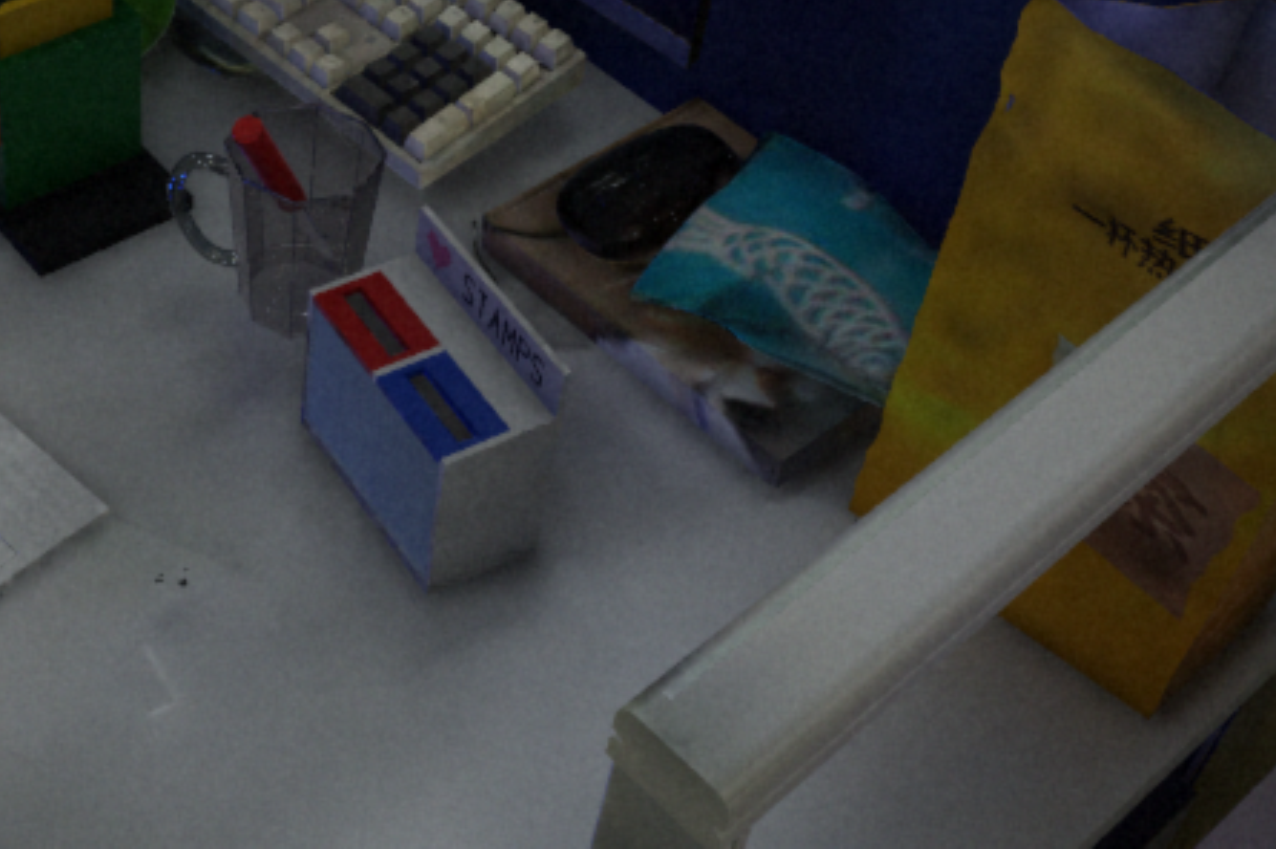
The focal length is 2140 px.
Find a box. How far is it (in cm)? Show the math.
Pixel: (468, 408)
Endpoints: (345, 278), (538, 538)
Size in pixels = √((538 − 345)² + (538 − 278)²) = 324 px
Real size ≈ 15.6 cm
Distance = focal length × real size / size in pixels = 2140 × 15.6 / 324 = 103.0 cm
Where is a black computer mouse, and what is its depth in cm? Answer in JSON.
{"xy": [635, 216], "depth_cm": 114.4}
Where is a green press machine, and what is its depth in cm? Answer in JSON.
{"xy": [44, 87], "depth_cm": 114.7}
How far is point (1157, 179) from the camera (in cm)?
84.6
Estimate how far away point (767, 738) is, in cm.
44.0
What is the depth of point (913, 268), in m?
1.096
